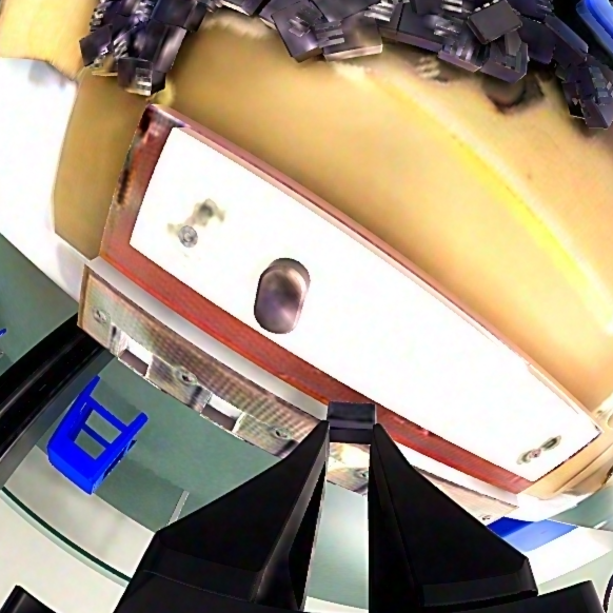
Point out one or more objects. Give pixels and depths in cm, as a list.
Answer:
- white sheet (1, 183): 12.7 cm

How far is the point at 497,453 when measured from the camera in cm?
11.3

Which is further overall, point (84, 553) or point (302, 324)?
point (84, 553)

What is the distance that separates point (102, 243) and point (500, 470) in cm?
21.1

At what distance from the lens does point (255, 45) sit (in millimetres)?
81

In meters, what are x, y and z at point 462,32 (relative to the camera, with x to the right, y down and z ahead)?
(0.041, -0.076, 0.060)

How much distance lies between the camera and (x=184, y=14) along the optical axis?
0.070 m

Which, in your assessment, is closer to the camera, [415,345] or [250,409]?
[415,345]

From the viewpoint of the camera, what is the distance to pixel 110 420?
1.311 meters

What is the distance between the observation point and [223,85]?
0.090 metres

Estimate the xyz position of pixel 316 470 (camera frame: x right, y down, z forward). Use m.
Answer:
(0.002, 0.042, 0.076)

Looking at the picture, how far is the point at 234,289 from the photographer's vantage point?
9.9 cm

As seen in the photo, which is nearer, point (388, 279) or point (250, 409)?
point (388, 279)

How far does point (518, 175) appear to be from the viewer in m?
0.084

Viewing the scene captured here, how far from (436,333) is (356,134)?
0.217 ft

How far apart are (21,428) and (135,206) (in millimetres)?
509

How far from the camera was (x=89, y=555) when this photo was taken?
1.065 metres
